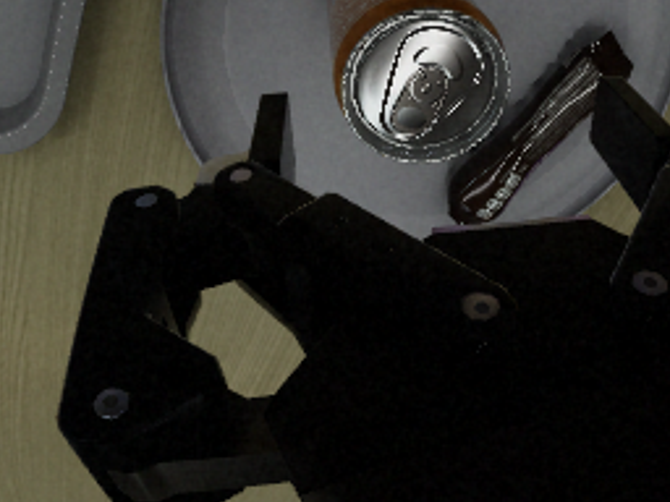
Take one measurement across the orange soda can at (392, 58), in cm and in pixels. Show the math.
Physical span ≈ 5.2 cm
Endpoints: (335, 88), (483, 13)
Span in the image = √((483 − 335)² + (88 − 13)²) = 166 px
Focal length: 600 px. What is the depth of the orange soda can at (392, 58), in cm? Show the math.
Depth = focal length × physical span ÷ span in the image = 600 × 5.2 ÷ 166 = 18.8 cm
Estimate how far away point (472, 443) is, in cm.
4.9
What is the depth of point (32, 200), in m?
0.321
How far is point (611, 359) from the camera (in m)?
0.076
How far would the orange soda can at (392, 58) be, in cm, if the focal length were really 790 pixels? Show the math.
Depth = focal length × physical span ÷ span in the image = 790 × 5.2 ÷ 166 = 24.7 cm
